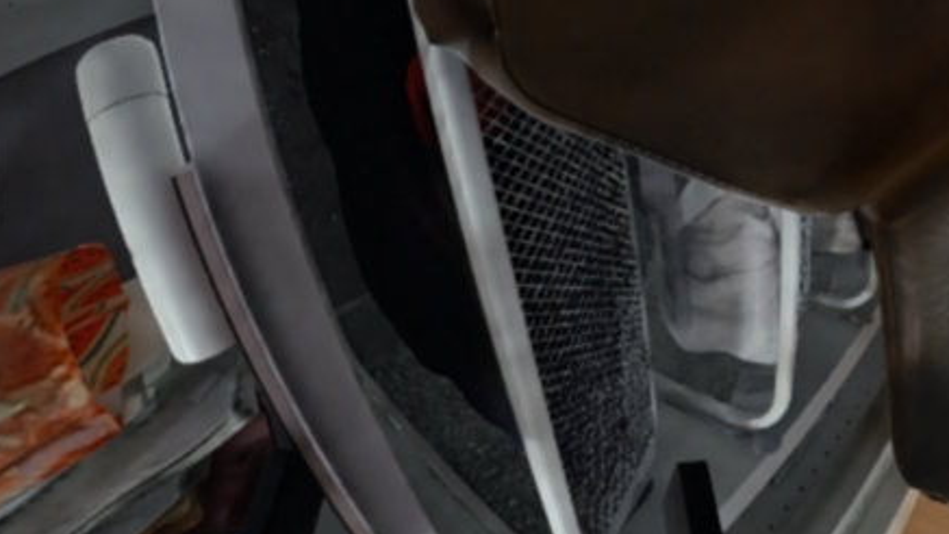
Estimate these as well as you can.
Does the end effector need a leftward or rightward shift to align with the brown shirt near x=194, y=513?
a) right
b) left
b)
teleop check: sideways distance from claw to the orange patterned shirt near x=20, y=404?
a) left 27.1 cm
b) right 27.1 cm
a)
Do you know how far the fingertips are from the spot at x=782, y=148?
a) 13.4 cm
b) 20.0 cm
a)
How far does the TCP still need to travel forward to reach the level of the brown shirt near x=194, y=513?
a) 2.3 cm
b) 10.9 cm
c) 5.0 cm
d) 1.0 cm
a)
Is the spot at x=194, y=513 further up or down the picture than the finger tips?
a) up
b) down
b)
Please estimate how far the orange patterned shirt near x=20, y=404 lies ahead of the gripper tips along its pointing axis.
1.4 cm
